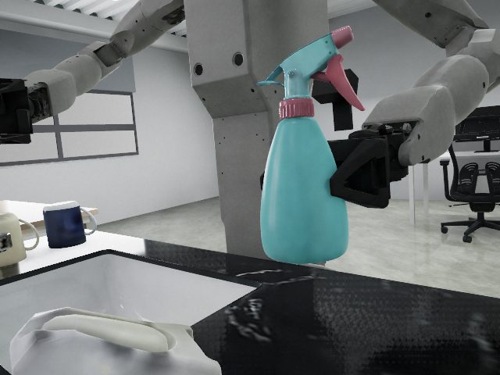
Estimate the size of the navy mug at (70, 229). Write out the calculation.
Physical span ≈ 10.1 cm
Edge pixels: (66, 201), (74, 246)
Span in pixels = √((74 − 66)² + (246 − 201)²) = 46 px
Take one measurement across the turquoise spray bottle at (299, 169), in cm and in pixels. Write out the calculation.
Physical span ≈ 12.7 cm
Edge pixels: (296, 117), (307, 263)
Span in pixels = √((307 − 296)² + (263 − 117)²) = 146 px
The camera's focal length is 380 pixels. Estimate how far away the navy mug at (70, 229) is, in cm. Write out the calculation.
Distance from the camera = focal length × physical span ÷ span in pixels = 380 × 10.1 ÷ 46 = 83.4 cm
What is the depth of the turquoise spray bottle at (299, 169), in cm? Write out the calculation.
Distance from the camera = focal length × physical span ÷ span in pixels = 380 × 12.7 ÷ 146 = 33.1 cm
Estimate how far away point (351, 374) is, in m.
0.321
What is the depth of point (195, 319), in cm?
65.3
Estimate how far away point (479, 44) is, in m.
0.689
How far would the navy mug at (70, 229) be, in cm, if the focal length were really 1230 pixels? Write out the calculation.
Distance from the camera = focal length × physical span ÷ span in pixels = 1230 × 10.1 ÷ 46 = 270.1 cm
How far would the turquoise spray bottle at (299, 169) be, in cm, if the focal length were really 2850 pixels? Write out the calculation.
Distance from the camera = focal length × physical span ÷ span in pixels = 2850 × 12.7 ÷ 146 = 247.9 cm
